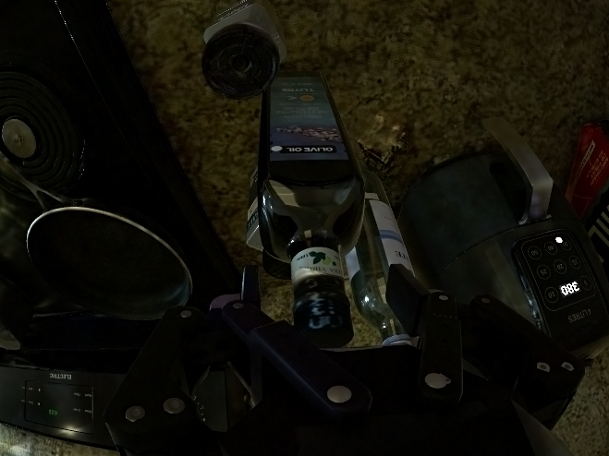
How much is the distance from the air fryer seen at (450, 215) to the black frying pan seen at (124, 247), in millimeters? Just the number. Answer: 458
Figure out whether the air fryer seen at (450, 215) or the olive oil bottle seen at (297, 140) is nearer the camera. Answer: olive oil bottle
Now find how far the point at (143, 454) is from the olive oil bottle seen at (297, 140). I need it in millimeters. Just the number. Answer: 222
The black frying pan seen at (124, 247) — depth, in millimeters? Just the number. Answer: 457
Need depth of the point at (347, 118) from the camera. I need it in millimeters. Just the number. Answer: 413
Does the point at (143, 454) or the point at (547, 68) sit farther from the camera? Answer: point at (547, 68)
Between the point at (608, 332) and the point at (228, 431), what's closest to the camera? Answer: point at (228, 431)
